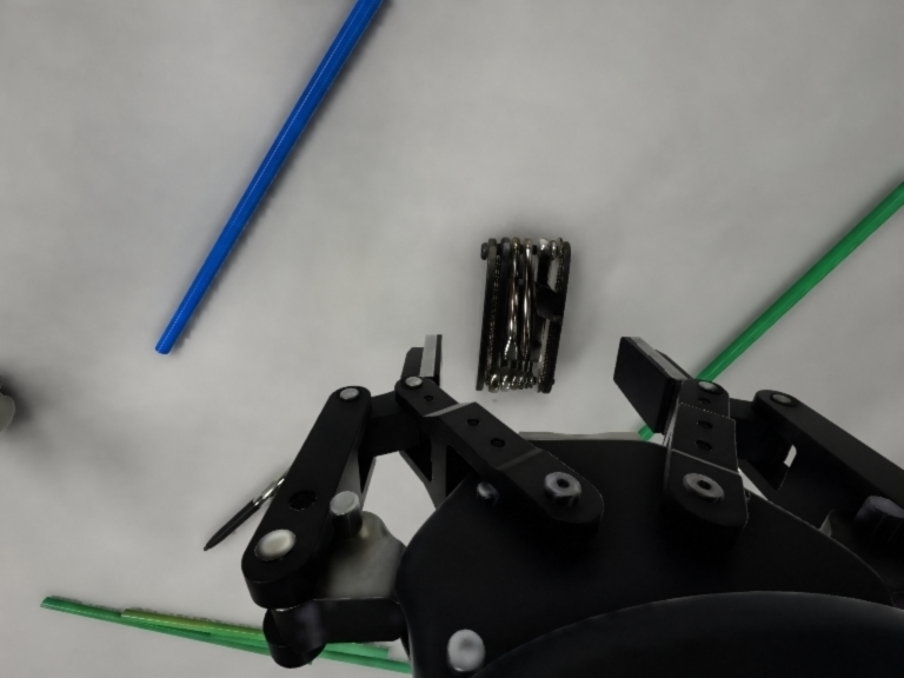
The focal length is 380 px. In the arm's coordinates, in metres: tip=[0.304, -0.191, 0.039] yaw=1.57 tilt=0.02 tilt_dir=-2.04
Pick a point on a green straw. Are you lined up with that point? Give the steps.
Green straw: pixel (862, 234)
Going straight down, the gripper lands at: (516, 328)
Error right in the picture ≈ 0.184 m
Error up in the picture ≈ 0.044 m
Picture right, in the arm's axes = (cos(yaw), sin(yaw)) = (cos(1.57), sin(1.57)) = (0.001, 1.000)
Picture up, in the arm's axes = (-sin(yaw), cos(yaw)) = (-1.000, 0.001)
Move = error right × picture right + error up × picture up = 0.184 × (0.001, 1.000) + 0.044 × (-1.000, 0.001) = (-0.044, 0.184) m
Goal = tip + move = (0.304, -0.191) + (-0.044, 0.184) = (0.260, -0.007) m
Length of the move = √((-0.044)² + 0.184²) = 0.189 m
Lined up (within 0.02 m)? 0.189 ≥ 0.02, so no
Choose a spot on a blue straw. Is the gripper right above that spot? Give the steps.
Blue straw: pixel (354, 24)
Going straight down, the gripper lands at: (516, 328)
Error right in the picture ≈ -0.077 m
Error up in the picture ≈ 0.133 m
Picture right, in the arm's axes = (cos(yaw), sin(yaw)) = (cos(1.57), sin(1.57)) = (0.001, 1.000)
Picture up, in the arm's axes = (-sin(yaw), cos(yaw)) = (-1.000, 0.001)
Move = error right × picture right + error up × picture up = -0.077 × (0.001, 1.000) + 0.133 × (-1.000, 0.001) = (-0.133, -0.077) m
Goal = tip + move = (0.304, -0.191) + (-0.133, -0.077) = (0.171, -0.268) m
Length of the move = √((-0.133)² + (-0.077)²) = 0.154 m
Lined up (within 0.02 m)? 0.154 ≥ 0.02, so no
